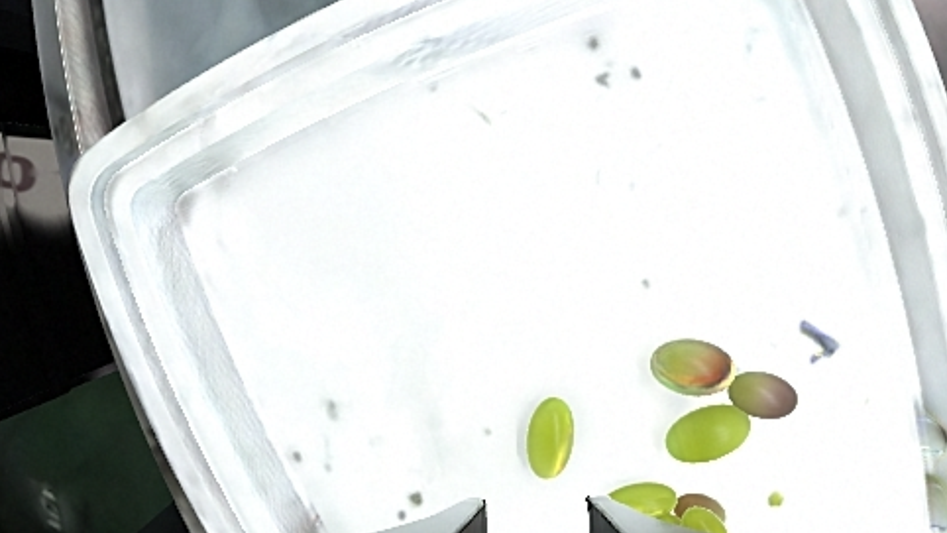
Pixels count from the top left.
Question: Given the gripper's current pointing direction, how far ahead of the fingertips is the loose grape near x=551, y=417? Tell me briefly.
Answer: I'd say 6.8cm.

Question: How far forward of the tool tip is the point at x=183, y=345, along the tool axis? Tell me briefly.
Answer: 5.6cm forward.

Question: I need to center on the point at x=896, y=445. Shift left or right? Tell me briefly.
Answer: Right, judging by the image.

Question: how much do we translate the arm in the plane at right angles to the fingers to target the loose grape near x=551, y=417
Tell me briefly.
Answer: Translate 0.5cm to the right and 0.1cm up.

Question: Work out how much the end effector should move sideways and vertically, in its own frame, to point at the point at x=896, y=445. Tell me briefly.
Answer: Move the gripper 15.1cm to the right and 2.2cm down.

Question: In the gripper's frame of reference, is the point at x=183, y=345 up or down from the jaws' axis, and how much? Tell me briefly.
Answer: A correction of 2.8cm up.

